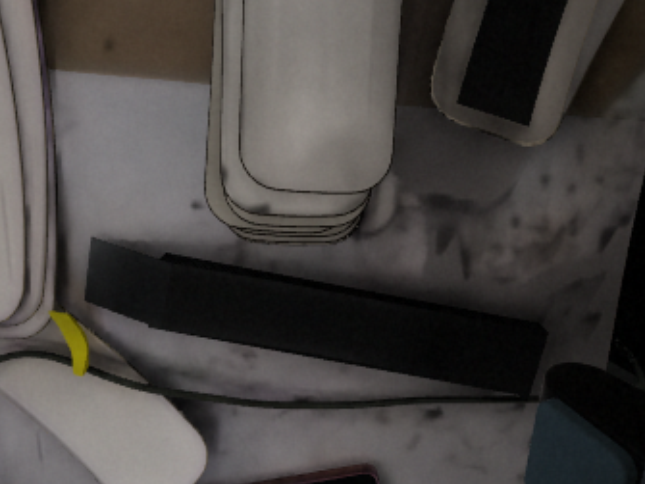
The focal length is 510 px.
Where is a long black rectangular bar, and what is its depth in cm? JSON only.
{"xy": [214, 305], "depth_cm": 28.6}
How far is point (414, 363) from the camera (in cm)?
29.4
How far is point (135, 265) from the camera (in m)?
0.289
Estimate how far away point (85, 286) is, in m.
0.307
